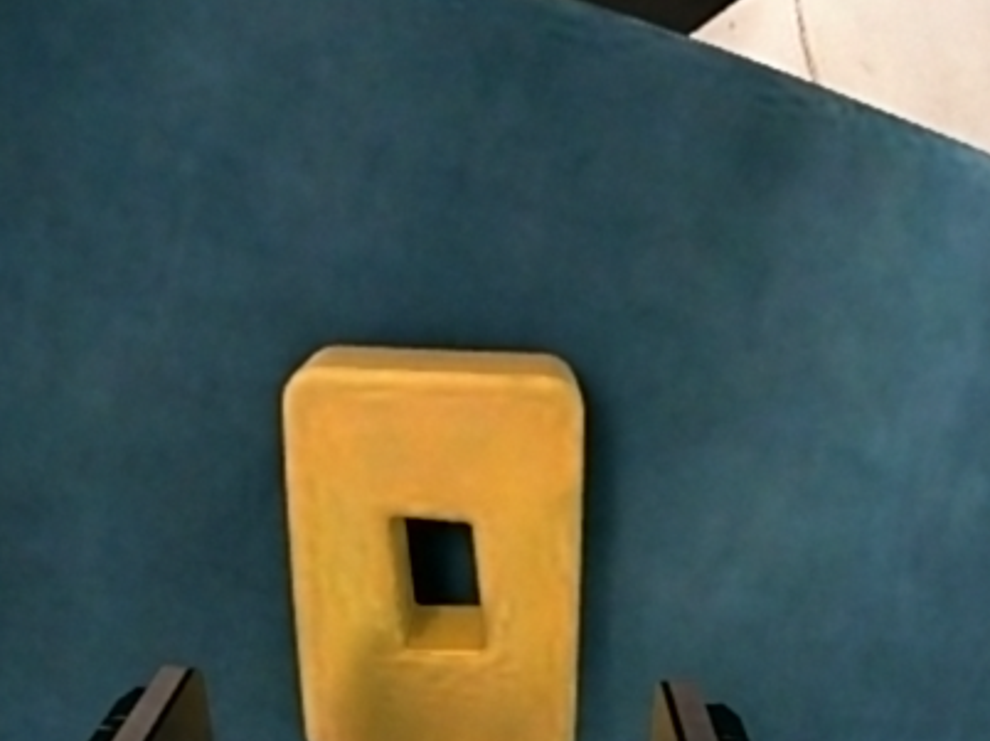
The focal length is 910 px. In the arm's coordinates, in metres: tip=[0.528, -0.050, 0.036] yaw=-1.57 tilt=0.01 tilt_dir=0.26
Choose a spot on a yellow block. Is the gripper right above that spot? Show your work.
Yellow block: at (501, 673)
Spot straight below the gripper: (452, 542)
Error right in the picture: about 0.013 m
Error up in the picture: about -0.025 m
Picture right, in the arm's axes = (cos(yaw), sin(yaw)) = (cos(-1.57), sin(-1.57)) = (0.001, -1.000)
Picture up, in the arm's axes = (-sin(yaw), cos(yaw)) = (1.000, 0.001)
Move = error right * picture right + error up * picture up = 0.013 * (0.001, -1.000) + (-0.025) * (1.000, 0.001) = (-0.025, -0.013) m
New position = tip + move = (0.528, -0.050) + (-0.025, -0.013) = (0.503, -0.063) m
Length of the move = sqrt((-0.025)^2 + (-0.013)^2) = 0.028 m
Lined up (within 0.02 m)? 0.028 >= 0.02, so no
